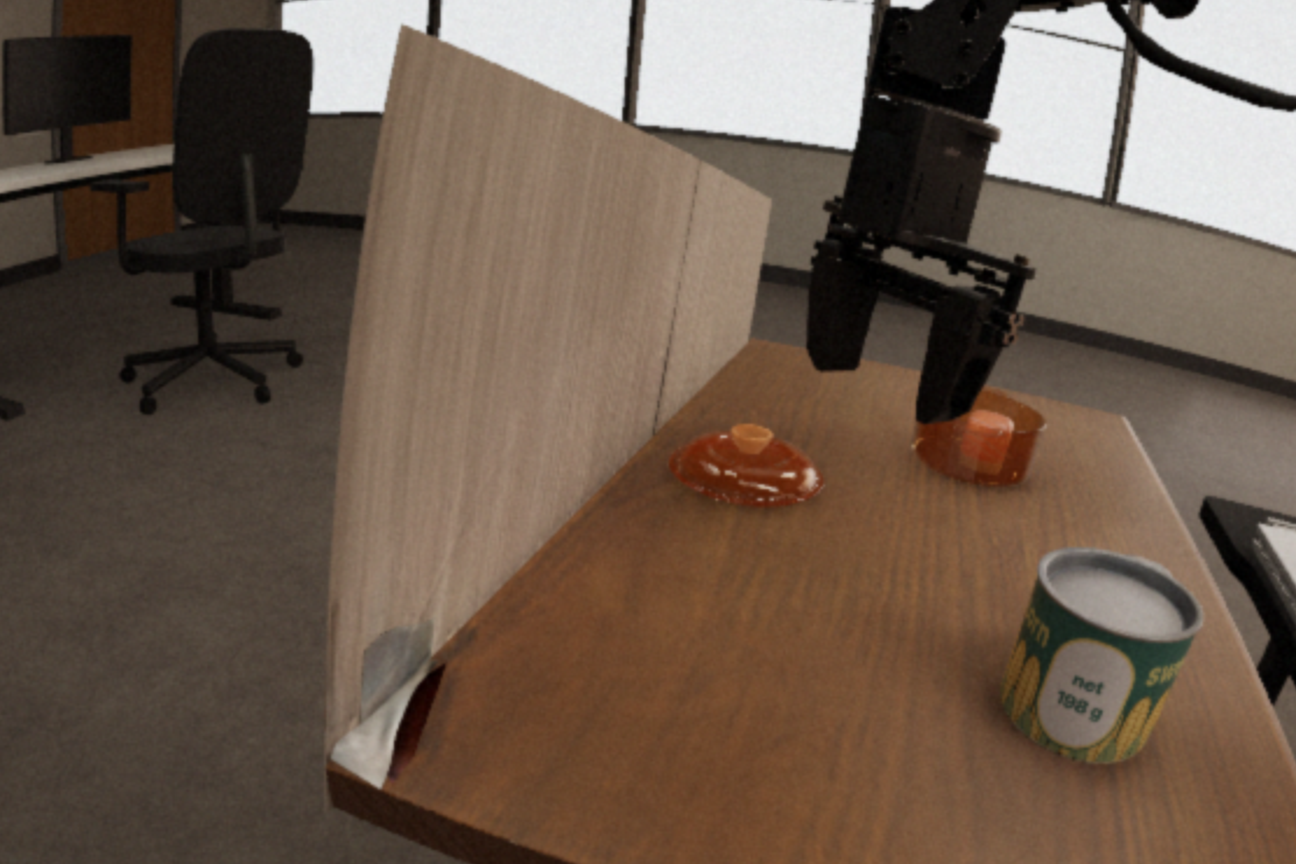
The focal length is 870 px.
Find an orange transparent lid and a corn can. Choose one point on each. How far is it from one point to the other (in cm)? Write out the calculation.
Orange transparent lid: pixel (754, 469), depth: about 45.6 cm
Corn can: pixel (1045, 681), depth: about 28.2 cm
Difference across the image: about 11.6 cm
Depth difference = 45.6 - 28.2 = 17.4 cm
Distance = sqrt(difference across the image^2 + depth difference^2) = sqrt(11.6^2 + 17.4^2) = 20.9 cm
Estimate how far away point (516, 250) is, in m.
0.307
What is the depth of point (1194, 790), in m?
0.264
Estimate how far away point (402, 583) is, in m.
0.281
